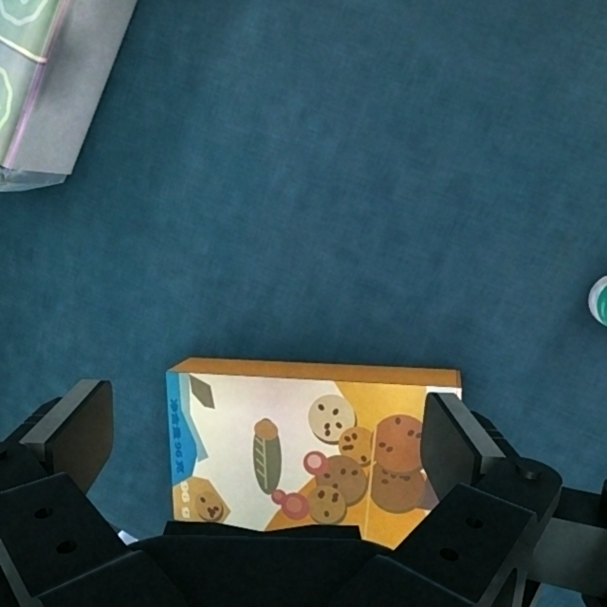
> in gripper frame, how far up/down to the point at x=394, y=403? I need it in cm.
3.9 down
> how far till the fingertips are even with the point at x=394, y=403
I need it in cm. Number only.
8.8
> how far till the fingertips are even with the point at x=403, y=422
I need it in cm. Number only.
8.6
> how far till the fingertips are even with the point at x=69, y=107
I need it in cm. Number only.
15.4
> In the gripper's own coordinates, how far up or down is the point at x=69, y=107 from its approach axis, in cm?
10.0 up
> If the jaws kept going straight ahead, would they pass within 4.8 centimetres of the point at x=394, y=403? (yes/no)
No.
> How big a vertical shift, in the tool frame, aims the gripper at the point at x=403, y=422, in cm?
4.7 down
